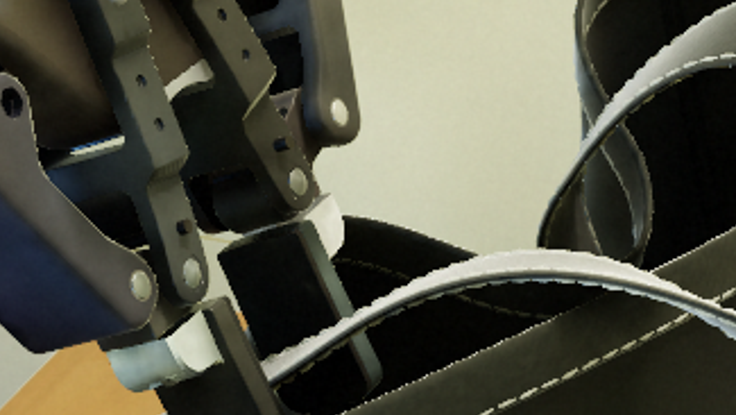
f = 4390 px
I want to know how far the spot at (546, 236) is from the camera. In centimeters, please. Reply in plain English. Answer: The depth is 97.6cm.
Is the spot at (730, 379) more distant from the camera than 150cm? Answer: no
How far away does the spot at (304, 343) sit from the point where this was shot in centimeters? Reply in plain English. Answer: I'd estimate 86.5cm.
